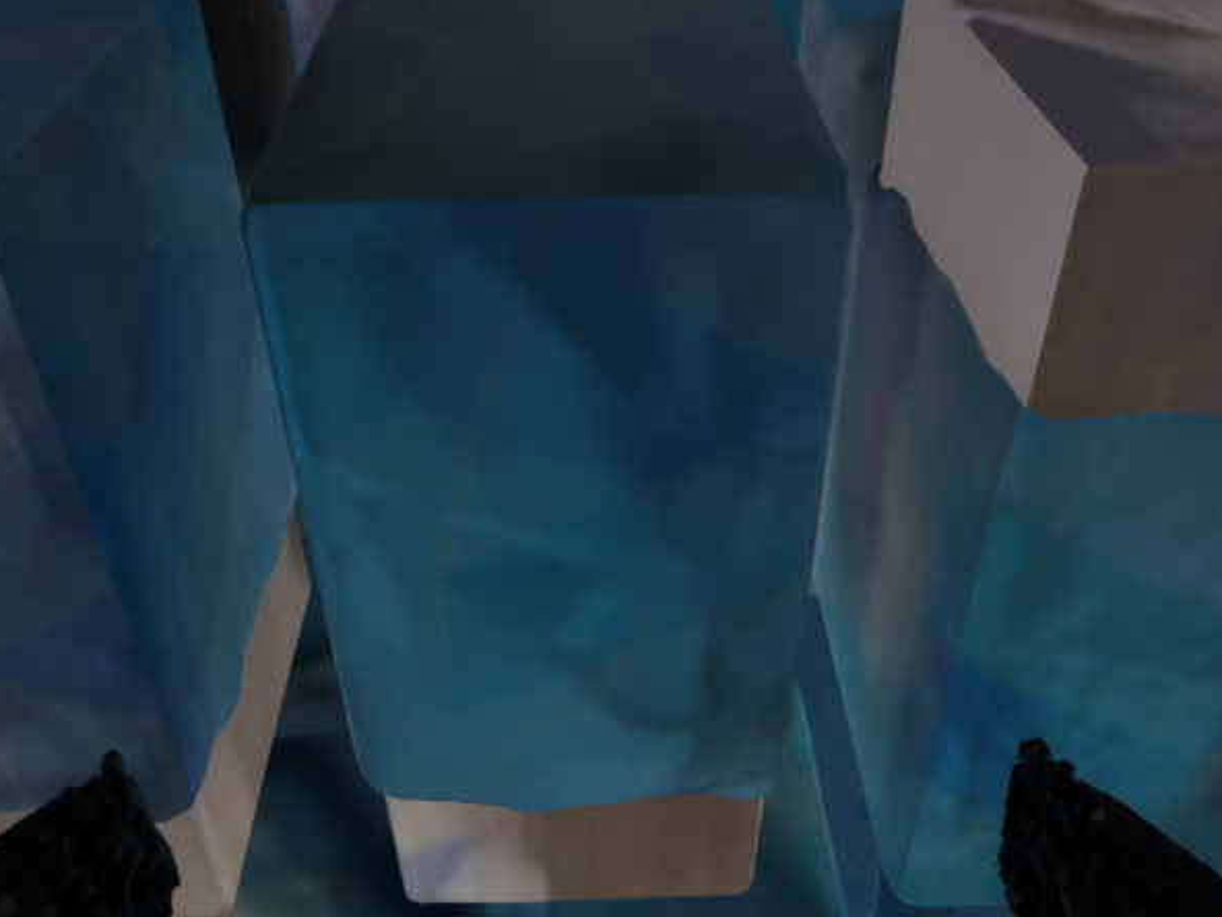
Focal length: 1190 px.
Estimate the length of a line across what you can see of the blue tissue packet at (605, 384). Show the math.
True size ≈ 6.5 cm
Opposite edges: (274, 389), (835, 381)
Apparent size = √((835 - 274)² + (389 - 381)²) = 561 px
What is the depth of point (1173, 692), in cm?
17.5
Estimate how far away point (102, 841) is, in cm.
9.9
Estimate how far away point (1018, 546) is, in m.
0.157
